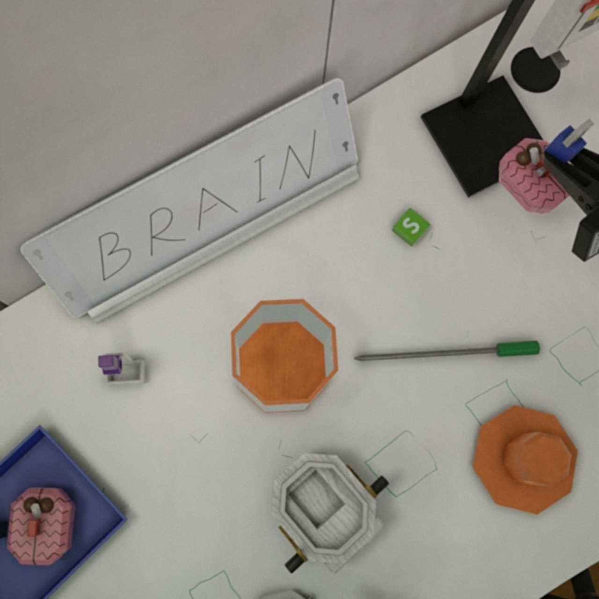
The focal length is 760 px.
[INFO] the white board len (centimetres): 35
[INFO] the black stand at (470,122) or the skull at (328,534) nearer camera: skull
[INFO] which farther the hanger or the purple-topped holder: purple-topped holder
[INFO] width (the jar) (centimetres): 10
